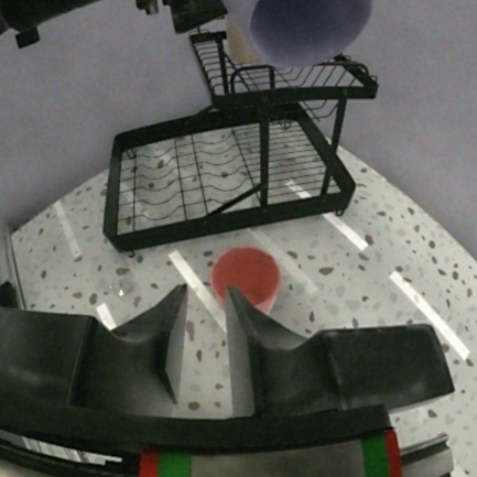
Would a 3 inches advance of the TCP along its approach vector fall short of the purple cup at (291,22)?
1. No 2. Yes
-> 2
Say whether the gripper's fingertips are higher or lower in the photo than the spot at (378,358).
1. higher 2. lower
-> 1
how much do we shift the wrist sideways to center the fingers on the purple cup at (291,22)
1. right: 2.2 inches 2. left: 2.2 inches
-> 1
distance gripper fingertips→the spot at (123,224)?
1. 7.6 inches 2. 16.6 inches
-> 2
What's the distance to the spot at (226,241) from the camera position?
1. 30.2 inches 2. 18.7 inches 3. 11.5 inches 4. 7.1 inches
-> 2
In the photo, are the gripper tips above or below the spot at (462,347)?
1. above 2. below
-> 1
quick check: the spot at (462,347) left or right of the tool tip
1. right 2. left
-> 1
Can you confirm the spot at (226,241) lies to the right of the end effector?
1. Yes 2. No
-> 1
